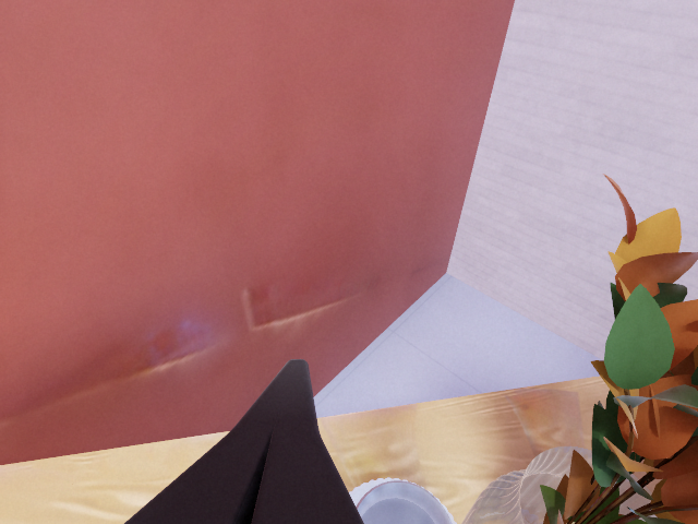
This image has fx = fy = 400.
Work out how far pixel <118, 2> is from the camera's viewpoint. [centimetres] A rough figure will do. Write numbers in words.
Answer: forty-three centimetres
So how far away from us is pixel <39, 87> in this picture in centimetres? A rough figure will do. Write numbers in words.
Answer: forty-two centimetres
Estimate, in the real 3D scene, the distance from pixel <84, 50> to pixel <618, 261>. [centimetres] A rough figure will do. Write numbers in words.
Answer: fifty-three centimetres
Is pixel <251, 197> less than 31 centimetres out from the lens? Return a boolean.
Answer: false
Report the depth value at pixel <27, 33>. [centimetres] A rough figure will do. Write numbers in words.
Answer: thirty-nine centimetres
